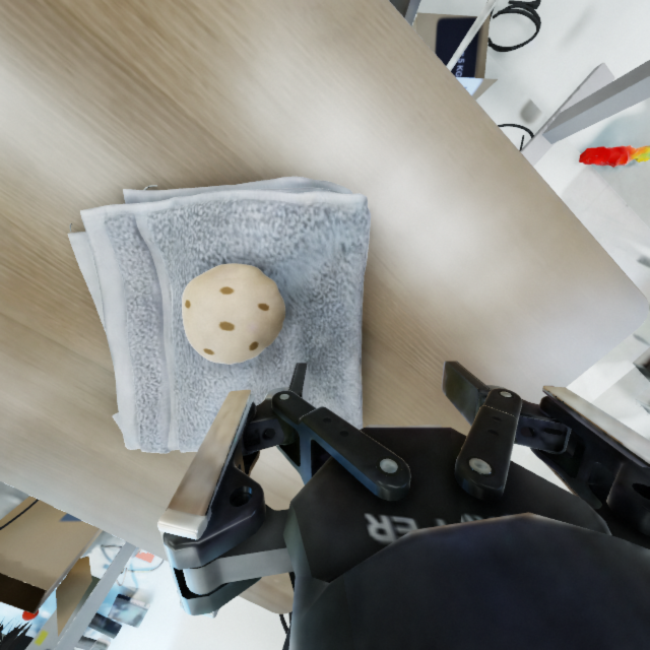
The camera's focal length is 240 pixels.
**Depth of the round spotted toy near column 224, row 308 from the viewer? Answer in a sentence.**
That's 0.111 m.

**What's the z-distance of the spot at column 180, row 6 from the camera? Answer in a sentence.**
That's 0.125 m.

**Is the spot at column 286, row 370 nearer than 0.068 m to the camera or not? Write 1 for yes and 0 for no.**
0

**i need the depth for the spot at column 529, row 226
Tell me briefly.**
0.155 m from the camera.

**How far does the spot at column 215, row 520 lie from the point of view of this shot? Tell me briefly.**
Depth: 0.060 m.

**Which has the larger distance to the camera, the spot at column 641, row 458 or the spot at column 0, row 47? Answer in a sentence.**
The spot at column 0, row 47 is the more distant one.

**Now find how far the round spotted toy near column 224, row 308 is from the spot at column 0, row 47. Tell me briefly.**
Just about 0.191 m.

